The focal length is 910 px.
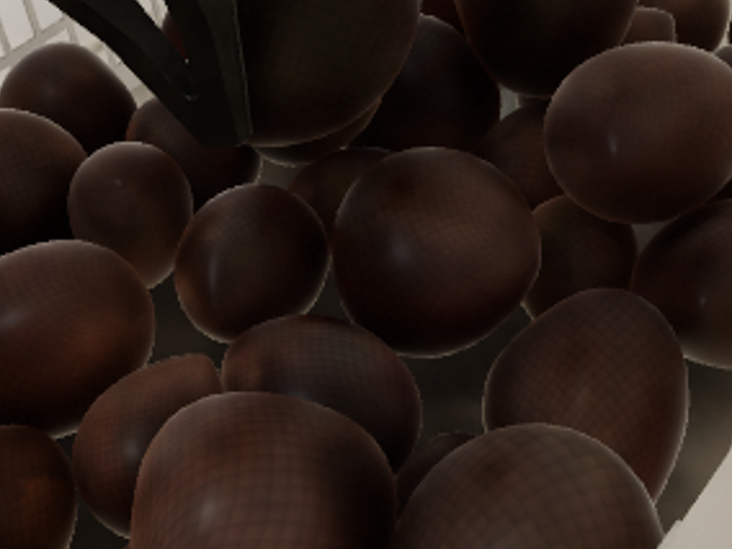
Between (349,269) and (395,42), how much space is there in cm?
5.7

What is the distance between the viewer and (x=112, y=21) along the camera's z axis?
0.682 feet

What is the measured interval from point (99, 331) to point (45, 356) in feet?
0.05

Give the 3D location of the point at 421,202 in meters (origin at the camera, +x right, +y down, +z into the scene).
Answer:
(0.013, -0.018, 0.238)

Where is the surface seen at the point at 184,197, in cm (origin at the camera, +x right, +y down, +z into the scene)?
(-5.4, -2.3, 26.5)

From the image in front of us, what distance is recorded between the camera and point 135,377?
0.22m

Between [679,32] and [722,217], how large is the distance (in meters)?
0.13

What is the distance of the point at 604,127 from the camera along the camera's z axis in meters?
0.23

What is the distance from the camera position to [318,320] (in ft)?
0.77

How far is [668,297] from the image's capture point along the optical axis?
0.24 metres

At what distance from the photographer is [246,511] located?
154mm

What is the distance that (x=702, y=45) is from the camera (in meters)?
0.35

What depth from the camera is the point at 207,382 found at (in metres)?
0.22

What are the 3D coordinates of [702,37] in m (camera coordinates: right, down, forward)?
(0.113, -0.081, 0.345)

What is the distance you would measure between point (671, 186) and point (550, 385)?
0.06 meters

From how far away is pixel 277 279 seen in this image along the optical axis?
254mm
